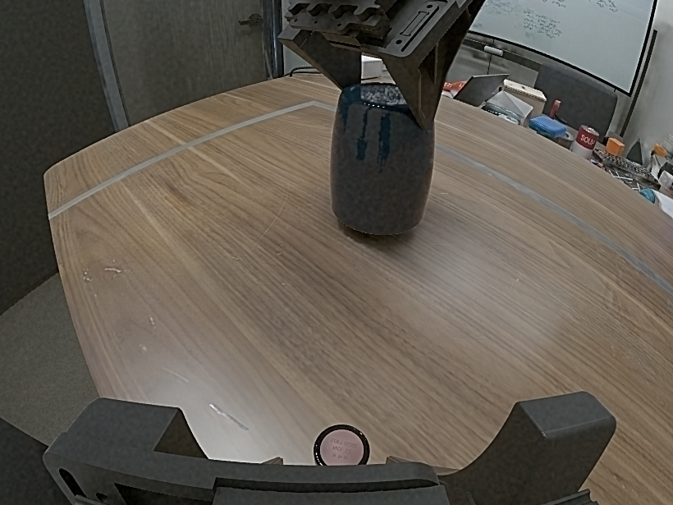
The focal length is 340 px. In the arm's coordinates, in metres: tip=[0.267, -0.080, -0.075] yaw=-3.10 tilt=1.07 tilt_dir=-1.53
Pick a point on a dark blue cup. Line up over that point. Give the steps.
Dark blue cup: at (371, 159)
Going straight down, the gripper lands at: (334, 466)
Offset right in the image: about 0.028 m
Offset up in the image: about 0.178 m
Image right, in the arm's axes = (cos(yaw), sin(yaw)) = (cos(-3.10), sin(-3.10)) = (-0.999, -0.042)
Image up, in the arm's axes = (-sin(yaw), cos(yaw)) = (0.042, -0.999)
Move = offset right * image right + offset up * image up = 0.028 * (-0.999, -0.042) + 0.178 * (0.042, -0.999) = (-0.020, -0.179) m
Target = tip + move = (0.267, -0.080) + (-0.020, -0.179) = (0.247, -0.259) m
Length of the move = sqrt((-0.020)^2 + (-0.179)^2) = 0.180 m
Lined up before moving (within 0.02 m)? 0.180 >= 0.02, so no
